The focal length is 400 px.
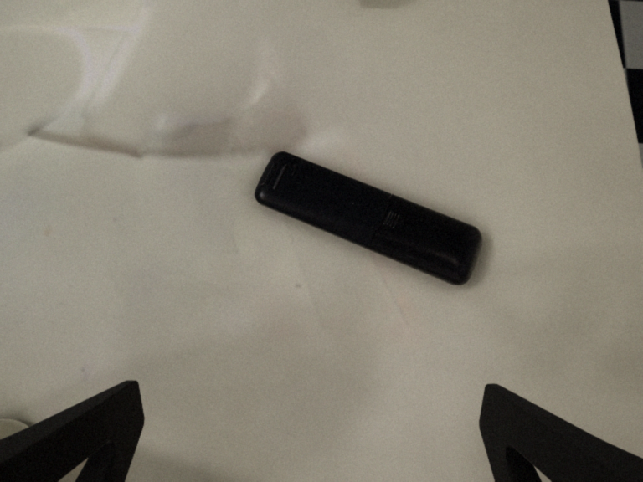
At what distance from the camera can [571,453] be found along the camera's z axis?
70 millimetres

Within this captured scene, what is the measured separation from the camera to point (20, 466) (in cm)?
6.5

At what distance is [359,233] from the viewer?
240 millimetres

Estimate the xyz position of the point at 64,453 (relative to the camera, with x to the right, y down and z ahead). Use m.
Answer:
(-0.048, 0.040, 0.075)

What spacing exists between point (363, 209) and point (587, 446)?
0.181 m

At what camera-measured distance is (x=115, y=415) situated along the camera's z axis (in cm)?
9.3

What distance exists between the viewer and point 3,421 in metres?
0.221

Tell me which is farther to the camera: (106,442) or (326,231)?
(326,231)

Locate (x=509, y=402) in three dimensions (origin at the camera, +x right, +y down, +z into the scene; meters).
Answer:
(0.042, 0.036, 0.091)

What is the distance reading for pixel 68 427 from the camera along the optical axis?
0.250 ft

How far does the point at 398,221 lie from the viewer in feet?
0.778

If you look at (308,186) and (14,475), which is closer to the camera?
(14,475)

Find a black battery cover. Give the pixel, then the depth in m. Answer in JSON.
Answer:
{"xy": [393, 236], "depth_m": 0.236}

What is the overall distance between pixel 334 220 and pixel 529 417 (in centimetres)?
17.1

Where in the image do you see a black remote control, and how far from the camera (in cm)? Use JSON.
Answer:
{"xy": [350, 211], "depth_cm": 24.2}

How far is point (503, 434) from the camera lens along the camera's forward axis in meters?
0.093

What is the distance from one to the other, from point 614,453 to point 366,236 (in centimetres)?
17.8

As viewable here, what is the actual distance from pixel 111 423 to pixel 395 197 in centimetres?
19.3

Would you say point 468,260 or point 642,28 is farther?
point 642,28
